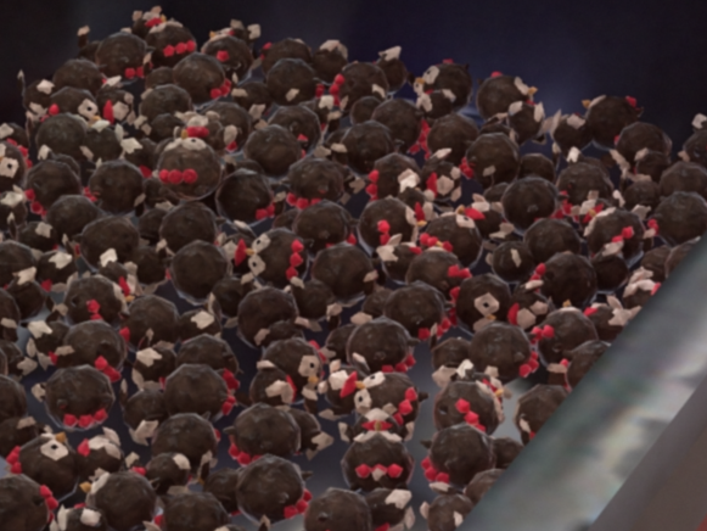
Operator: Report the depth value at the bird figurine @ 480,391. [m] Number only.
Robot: 1.011
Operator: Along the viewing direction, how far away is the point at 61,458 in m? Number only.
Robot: 0.980
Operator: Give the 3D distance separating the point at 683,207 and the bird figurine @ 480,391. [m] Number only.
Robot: 0.154
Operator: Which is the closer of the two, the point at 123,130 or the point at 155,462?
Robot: point at 155,462
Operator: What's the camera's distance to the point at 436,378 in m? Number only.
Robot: 1.045
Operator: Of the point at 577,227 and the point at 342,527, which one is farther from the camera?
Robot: point at 577,227
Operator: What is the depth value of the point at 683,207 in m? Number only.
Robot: 1.127
